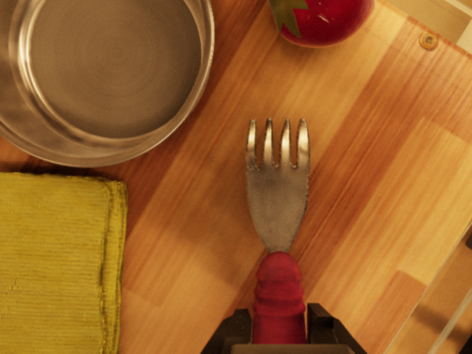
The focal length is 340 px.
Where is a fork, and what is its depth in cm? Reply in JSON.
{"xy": [280, 284], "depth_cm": 12.5}
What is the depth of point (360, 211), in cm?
16.2
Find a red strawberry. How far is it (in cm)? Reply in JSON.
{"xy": [329, 7], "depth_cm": 11.9}
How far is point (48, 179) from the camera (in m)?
0.152
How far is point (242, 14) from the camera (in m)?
0.155
